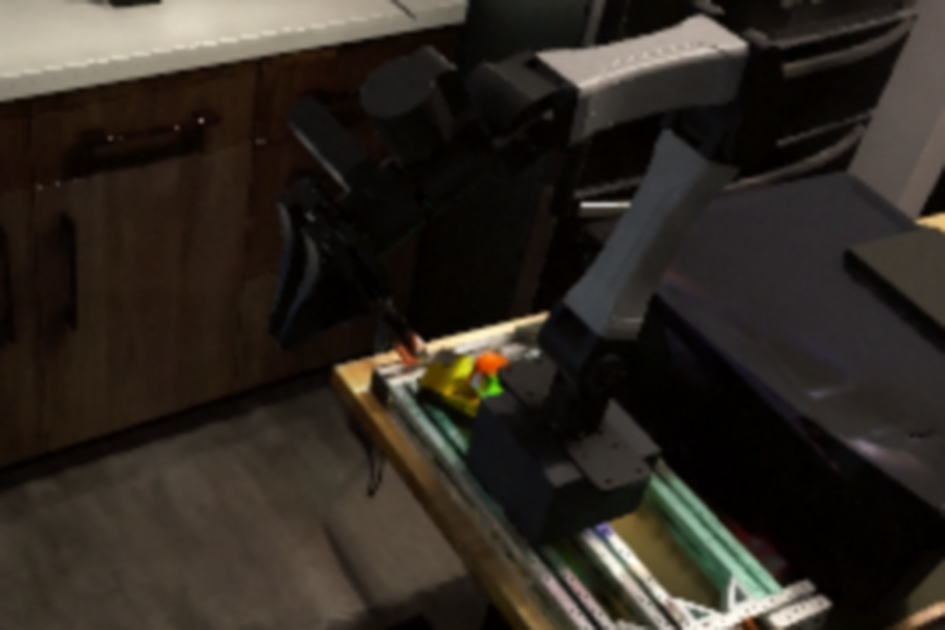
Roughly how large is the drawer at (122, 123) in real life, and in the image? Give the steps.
True size ≈ 37.5 cm
Endpoints: (28, 141), (254, 100)
Size in pixels = √((254 - 28)² + (141 - 100)²) = 230 px
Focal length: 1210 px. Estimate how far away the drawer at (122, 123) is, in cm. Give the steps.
Depth = focal length · true size / size in pixels = 1210 · 37.5 / 230 = 197.3 cm
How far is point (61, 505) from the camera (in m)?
2.223
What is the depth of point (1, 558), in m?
2.112
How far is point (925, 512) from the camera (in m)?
1.182
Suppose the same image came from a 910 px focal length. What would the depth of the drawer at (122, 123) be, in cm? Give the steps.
Depth = focal length · true size / size in pixels = 910 · 37.5 / 230 = 148.4 cm
